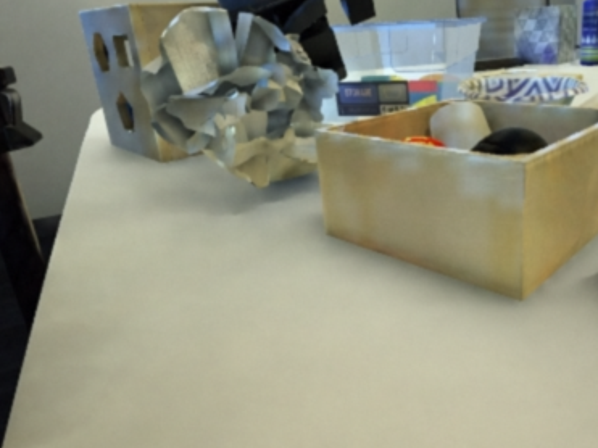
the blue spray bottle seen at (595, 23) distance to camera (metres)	0.96
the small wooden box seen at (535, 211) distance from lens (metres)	0.20
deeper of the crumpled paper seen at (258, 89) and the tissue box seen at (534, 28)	tissue box
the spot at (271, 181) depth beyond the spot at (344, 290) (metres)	0.18
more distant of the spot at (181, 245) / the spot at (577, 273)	spot at (181, 245)
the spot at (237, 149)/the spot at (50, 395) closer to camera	spot at (50, 395)
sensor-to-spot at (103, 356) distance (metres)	0.23
